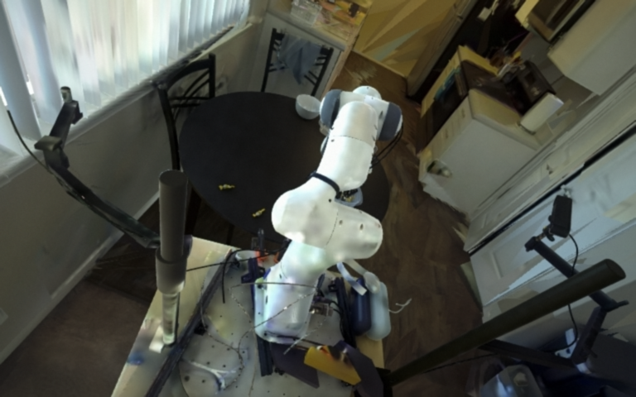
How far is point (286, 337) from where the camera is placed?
845 millimetres

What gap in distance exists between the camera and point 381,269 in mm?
2323

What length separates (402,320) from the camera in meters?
2.105

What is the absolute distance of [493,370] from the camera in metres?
2.109

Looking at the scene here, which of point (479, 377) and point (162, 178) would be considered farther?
point (479, 377)

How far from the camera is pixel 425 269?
2.483 metres

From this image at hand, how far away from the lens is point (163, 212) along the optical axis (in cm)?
39.7

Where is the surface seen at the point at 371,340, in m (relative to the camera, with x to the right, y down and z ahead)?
(0.166, 0.442, 1.012)

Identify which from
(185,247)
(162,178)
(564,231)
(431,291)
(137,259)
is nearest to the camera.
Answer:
(162,178)

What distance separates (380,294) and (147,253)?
136.1 centimetres

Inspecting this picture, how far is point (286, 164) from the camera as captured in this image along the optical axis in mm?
1549

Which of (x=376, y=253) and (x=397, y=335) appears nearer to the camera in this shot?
(x=397, y=335)

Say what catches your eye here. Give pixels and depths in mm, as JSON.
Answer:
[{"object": "headset", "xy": [362, 294], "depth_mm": 971}, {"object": "black chair", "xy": [211, 70], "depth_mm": 1717}, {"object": "white bowl", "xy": [307, 107], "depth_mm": 1918}, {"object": "blue-gray cloth", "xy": [300, 55], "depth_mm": 2355}]

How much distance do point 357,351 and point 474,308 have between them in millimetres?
1876

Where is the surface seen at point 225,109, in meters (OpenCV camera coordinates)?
(-0.470, -0.453, 1.654)

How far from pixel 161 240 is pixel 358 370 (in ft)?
2.179

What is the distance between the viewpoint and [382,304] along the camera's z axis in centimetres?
100.5

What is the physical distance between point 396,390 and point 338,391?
3.733 ft
